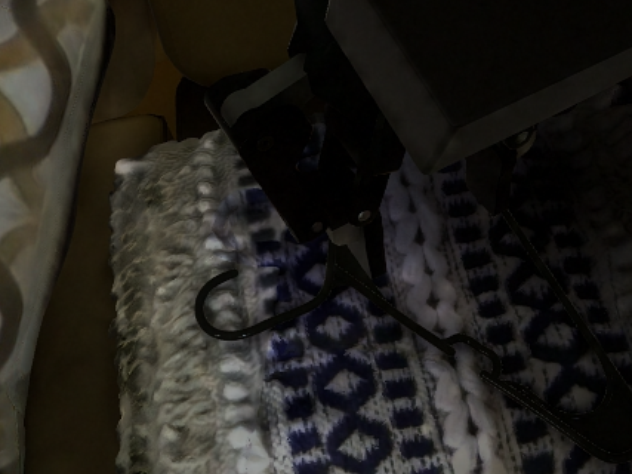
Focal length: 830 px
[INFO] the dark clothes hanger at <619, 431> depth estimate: 49.1cm
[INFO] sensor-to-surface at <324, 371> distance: 54.9cm
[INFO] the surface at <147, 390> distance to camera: 56.9cm
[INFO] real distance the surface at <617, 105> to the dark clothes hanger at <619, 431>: 29.9cm
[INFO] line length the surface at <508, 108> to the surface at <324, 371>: 43.0cm
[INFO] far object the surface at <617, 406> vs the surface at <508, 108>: The surface at <617, 406>
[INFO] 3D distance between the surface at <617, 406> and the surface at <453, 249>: 15.8cm
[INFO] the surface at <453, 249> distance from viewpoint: 59.0cm
